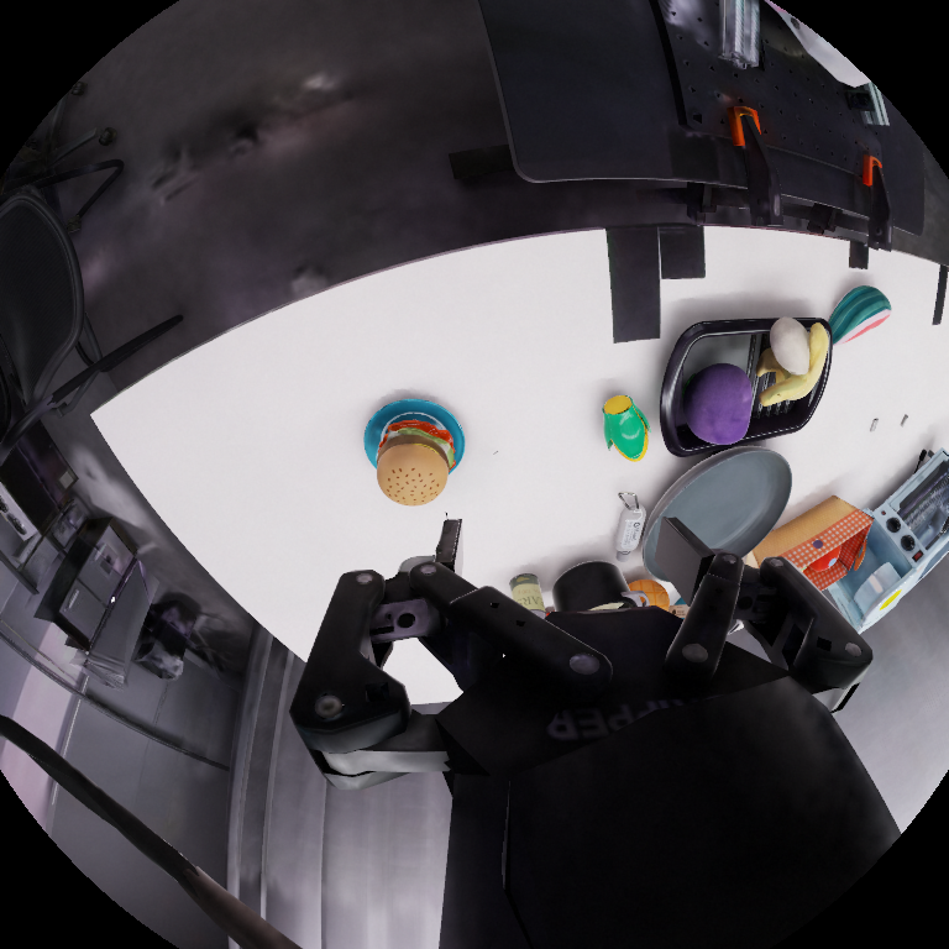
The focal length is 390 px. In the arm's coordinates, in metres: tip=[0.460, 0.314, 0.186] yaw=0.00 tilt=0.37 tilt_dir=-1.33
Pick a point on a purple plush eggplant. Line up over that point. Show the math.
Purple plush eggplant: pixel (707, 393)
Spot straight below the gripper: (501, 357)
Error right in the image ≈ 0.193 m
Error up in the image ≈ -0.016 m
Image right, in the arm's axes = (cos(yaw), sin(yaw)) = (cos(0.00), sin(0.00)) = (1.000, 0.000)
Image up, in the arm's axes = (-sin(yaw), cos(yaw)) = (0.000, 1.000)
Move = error right * image right + error up * image up = 0.193 * (1.000, 0.000) + (-0.016) * (0.000, 1.000) = (0.193, -0.016) m
New position = tip + move = (0.460, 0.314) + (0.193, -0.016) = (0.653, 0.298) m
Distance to move = sqrt(0.193^2 + (-0.016)^2) = 0.194 m
Lined up to begin with (within 0.02 m)? 0.194 >= 0.02, so no
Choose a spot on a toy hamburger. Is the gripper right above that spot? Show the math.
Toy hamburger: pixel (408, 454)
Spot straight below the gripper: (501, 357)
Error right in the image ≈ -0.085 m
Error up in the image ≈ -0.057 m
Image right, in the arm's axes = (cos(yaw), sin(yaw)) = (cos(0.00), sin(0.00)) = (1.000, 0.000)
Image up, in the arm's axes = (-sin(yaw), cos(yaw)) = (0.000, 1.000)
Move = error right * image right + error up * image up = -0.085 * (1.000, 0.000) + (-0.057) * (0.000, 1.000) = (-0.085, -0.057) m
New position = tip + move = (0.460, 0.314) + (-0.085, -0.057) = (0.375, 0.257) m
Distance to move = sqrt((-0.085)^2 + (-0.057)^2) = 0.102 m
Lined up (within 0.02 m)? 0.102 >= 0.02, so no
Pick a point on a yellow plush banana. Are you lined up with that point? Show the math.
Yellow plush banana: pixel (795, 349)
Spot straight below the gripper: (501, 357)
Error right in the image ≈ 0.271 m
Error up in the image ≈ 0.048 m
Image right, in the arm's axes = (cos(yaw), sin(yaw)) = (cos(0.00), sin(0.00)) = (1.000, 0.000)
Image up, in the arm's axes = (-sin(yaw), cos(yaw)) = (0.000, 1.000)
Move = error right * image right + error up * image up = 0.271 * (1.000, 0.000) + 0.048 * (0.000, 1.000) = (0.271, 0.048) m
New position = tip + move = (0.460, 0.314) + (0.271, 0.048) = (0.731, 0.362) m
Distance to move = sqrt(0.271^2 + 0.048^2) = 0.275 m
Lined up (within 0.02 m)? 0.275 >= 0.02, so no
